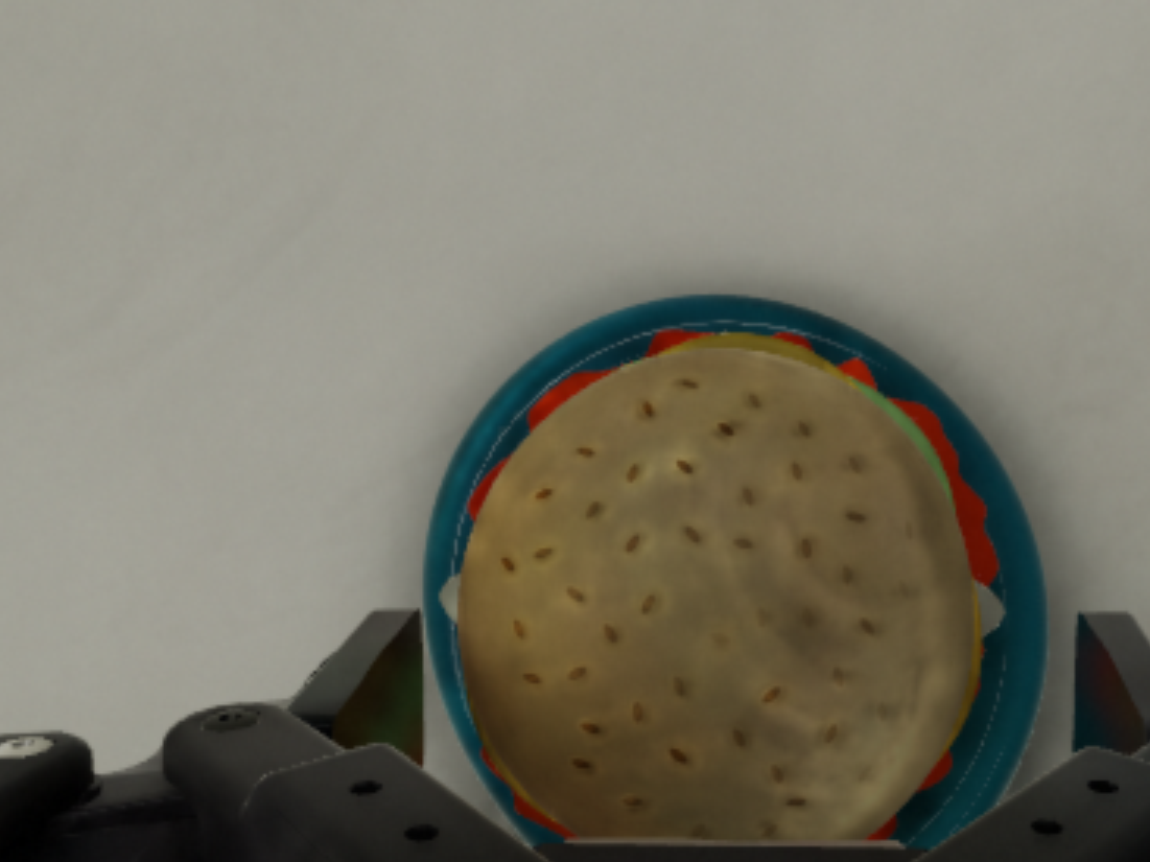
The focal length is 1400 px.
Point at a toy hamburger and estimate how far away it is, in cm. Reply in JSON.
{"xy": [781, 578], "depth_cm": 16.3}
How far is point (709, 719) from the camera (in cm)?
16.0
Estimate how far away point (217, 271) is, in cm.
24.2
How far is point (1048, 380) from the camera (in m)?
0.239
